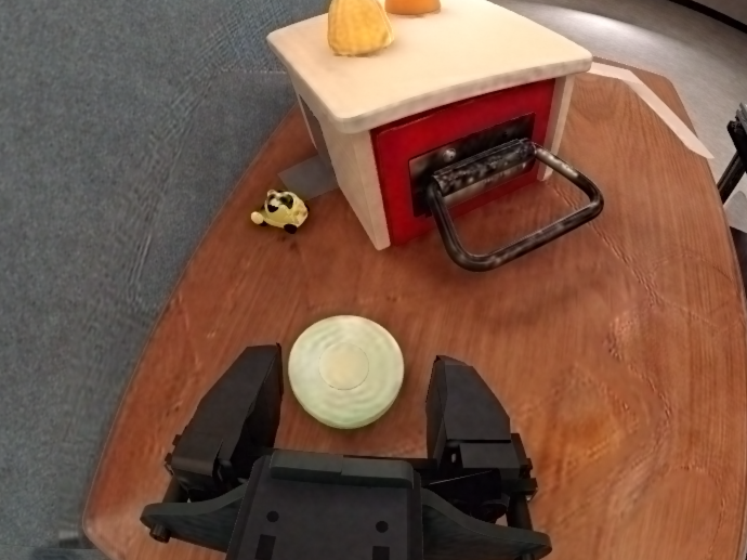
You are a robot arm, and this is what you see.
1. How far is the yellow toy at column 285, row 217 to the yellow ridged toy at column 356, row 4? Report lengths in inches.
5.3 inches
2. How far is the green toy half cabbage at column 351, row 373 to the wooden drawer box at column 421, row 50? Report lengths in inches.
6.3 inches
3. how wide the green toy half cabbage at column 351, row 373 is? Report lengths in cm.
5.0 centimetres
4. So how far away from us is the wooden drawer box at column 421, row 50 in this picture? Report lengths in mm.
159 millimetres
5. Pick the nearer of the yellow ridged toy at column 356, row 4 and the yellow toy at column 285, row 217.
the yellow ridged toy
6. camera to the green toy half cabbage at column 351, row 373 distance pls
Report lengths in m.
0.165 metres
